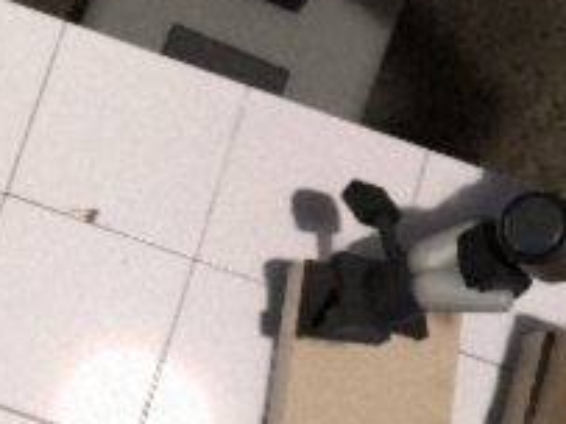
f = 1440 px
Query: Next, the distance between point x=355, y=391 and point x=411, y=316. In m, please.
Result: 0.16
Query: What's the z-distance of point x=302, y=4 from the camera in m?
Result: 2.24
Query: What distance separates point x=411, y=316 from the camera in m?
Result: 1.27
Query: From where the camera sits, does point x=324, y=15 lie nearer than point x=542, y=375? Reply YES or NO.
Result: NO
Query: What's the range from the camera to point x=330, y=364 in m?
Result: 1.40
Query: How much distance separates the camera from point x=355, y=391 in m?
Result: 1.40
Query: Need depth of point x=528, y=394 from the camera. In m, please.
Result: 1.45
